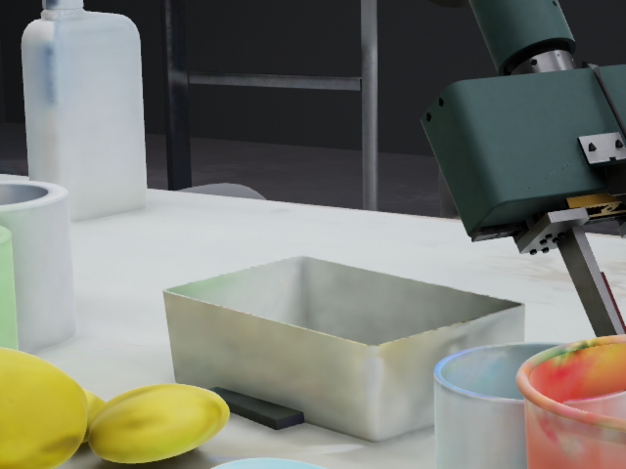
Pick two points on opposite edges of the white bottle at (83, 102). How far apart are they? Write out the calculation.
True span ~ 19.1 cm
Edge pixels: (79, 8), (88, 219)
Span in the image = sqrt((88 - 79)**2 + (219 - 8)**2) = 211 px
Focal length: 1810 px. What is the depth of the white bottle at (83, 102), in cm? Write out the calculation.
Distance from the camera = focal length * true span / span in the image = 1810 * 19.1 / 211 = 163.8 cm
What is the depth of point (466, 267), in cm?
143.3
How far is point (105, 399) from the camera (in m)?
1.11
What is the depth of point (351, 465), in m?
0.98
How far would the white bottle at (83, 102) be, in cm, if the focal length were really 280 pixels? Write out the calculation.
Distance from the camera = focal length * true span / span in the image = 280 * 19.1 / 211 = 25.3 cm
